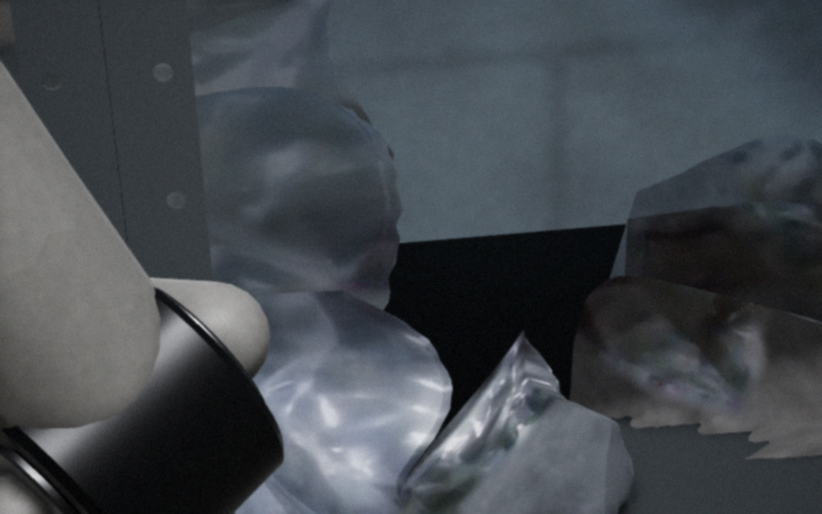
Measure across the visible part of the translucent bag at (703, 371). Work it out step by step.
Actual span ~ 7.7 cm
Edge pixels: (690, 423), (724, 295)
Span in the image = sqrt((724 - 690)**2 + (423 - 295)**2) = 132 px
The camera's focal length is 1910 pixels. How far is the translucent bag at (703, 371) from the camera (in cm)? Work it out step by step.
Distance = focal length * actual span / span in the image = 1910 * 7.7 / 132 = 111.4 cm
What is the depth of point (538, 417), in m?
0.986
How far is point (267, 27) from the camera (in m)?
1.069
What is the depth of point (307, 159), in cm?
100.8
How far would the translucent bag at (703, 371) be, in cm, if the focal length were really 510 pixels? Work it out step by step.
Distance = focal length * actual span / span in the image = 510 * 7.7 / 132 = 29.8 cm
